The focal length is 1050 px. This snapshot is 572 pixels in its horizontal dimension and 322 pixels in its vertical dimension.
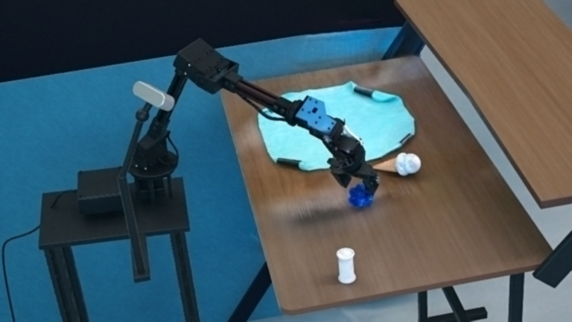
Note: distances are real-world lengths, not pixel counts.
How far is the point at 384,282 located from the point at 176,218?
0.49 meters

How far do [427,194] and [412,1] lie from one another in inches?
23.35

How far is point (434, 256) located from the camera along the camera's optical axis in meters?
1.78

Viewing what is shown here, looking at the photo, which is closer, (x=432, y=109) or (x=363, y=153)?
(x=363, y=153)

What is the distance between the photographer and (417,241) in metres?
1.82

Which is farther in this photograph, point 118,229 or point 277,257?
point 118,229

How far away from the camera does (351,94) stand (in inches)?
89.45

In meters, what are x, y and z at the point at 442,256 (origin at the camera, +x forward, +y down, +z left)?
(1.780, 0.162, -0.267)

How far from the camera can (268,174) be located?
2.04m

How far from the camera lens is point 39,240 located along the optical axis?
1.99 meters

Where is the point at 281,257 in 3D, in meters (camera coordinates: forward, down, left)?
(1.815, 0.168, 0.007)

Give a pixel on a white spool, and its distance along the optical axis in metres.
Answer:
(345, 256), 1.723 metres

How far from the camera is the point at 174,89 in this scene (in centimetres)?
192.2

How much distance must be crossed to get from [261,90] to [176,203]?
0.38 m

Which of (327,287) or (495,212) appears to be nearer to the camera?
(327,287)

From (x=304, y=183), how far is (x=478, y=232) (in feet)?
1.17

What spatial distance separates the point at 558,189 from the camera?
1.69 metres

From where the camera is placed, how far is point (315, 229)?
1.87m
